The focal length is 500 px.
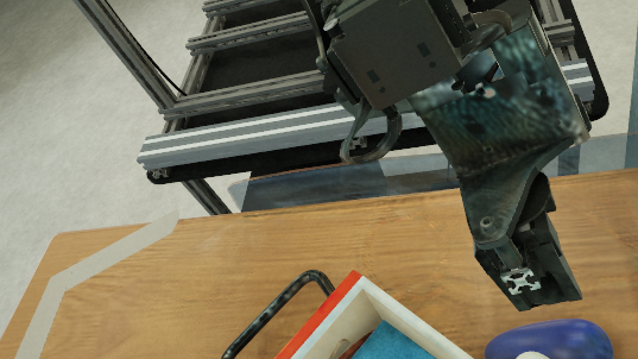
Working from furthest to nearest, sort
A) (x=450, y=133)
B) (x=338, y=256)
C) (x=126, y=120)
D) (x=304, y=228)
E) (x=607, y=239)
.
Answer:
1. (x=126, y=120)
2. (x=304, y=228)
3. (x=338, y=256)
4. (x=607, y=239)
5. (x=450, y=133)

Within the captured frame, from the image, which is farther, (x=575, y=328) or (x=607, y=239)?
(x=607, y=239)

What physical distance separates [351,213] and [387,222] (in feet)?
0.12

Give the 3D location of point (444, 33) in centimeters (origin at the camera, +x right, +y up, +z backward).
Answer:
(3.5, 4.0, -13.6)

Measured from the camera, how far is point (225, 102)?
0.64 meters

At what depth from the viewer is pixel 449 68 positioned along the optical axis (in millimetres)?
139

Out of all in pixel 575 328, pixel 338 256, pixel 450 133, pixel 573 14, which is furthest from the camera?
pixel 573 14

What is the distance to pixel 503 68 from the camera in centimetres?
15.6

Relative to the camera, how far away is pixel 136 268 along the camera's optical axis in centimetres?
49.8

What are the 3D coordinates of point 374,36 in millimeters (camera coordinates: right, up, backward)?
(16, 40, -137)

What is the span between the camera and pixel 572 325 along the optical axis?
0.29 meters

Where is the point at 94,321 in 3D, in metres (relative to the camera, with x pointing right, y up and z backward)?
(-0.208, -0.131, -0.474)

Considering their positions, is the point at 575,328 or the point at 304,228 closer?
the point at 575,328

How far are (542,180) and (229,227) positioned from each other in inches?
14.12

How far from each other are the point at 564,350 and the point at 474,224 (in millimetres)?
174

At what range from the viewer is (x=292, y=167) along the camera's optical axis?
0.81 m

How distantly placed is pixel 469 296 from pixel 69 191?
1721mm

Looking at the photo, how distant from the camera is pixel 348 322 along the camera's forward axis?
30.8 centimetres

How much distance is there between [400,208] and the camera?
434 mm

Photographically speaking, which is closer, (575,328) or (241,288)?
(575,328)

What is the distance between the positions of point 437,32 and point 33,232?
1.87m

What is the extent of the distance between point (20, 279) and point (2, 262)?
5.49 inches

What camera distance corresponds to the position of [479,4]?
634 millimetres
